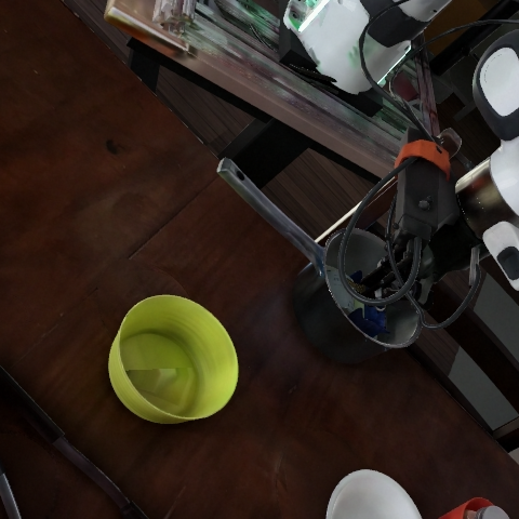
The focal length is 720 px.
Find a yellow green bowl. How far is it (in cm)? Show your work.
Pixel: (189, 360)
Endpoints: (109, 359), (237, 359)
Size in pixels = 237 - 109 = 128 px
Physical size ≈ 12.0 cm
Depth = focal length * physical size / size in pixels = 720 * 12.0 / 128 = 67.5 cm
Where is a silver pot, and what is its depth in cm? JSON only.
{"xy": [329, 319], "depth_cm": 78.6}
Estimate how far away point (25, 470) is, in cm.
55.8
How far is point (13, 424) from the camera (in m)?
0.569
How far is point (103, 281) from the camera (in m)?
0.688
